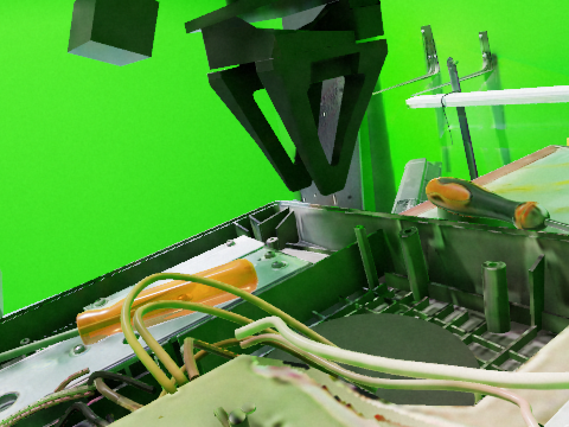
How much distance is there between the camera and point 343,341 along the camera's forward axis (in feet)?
0.781

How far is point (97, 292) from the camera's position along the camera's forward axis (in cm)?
31.9

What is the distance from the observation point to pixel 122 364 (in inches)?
8.95

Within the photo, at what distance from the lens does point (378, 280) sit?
0.293 m

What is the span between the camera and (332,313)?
0.263 metres

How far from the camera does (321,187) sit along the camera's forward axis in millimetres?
272

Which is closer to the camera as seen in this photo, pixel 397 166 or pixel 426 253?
pixel 426 253

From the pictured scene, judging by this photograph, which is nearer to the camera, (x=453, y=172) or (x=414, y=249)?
(x=414, y=249)

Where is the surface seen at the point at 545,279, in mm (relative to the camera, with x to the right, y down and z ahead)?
(107, 27, 216)

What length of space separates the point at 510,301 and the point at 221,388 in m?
0.161

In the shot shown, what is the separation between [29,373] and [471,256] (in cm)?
21.1

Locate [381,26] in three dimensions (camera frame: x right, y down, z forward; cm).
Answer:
(4.6, -8.9, 25.0)

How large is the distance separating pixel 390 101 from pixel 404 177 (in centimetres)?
53.5

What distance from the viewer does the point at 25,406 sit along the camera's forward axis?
21.2 cm

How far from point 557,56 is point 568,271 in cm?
144.0

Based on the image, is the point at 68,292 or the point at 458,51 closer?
the point at 68,292

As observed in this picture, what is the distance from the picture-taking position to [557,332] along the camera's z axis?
21.8 cm
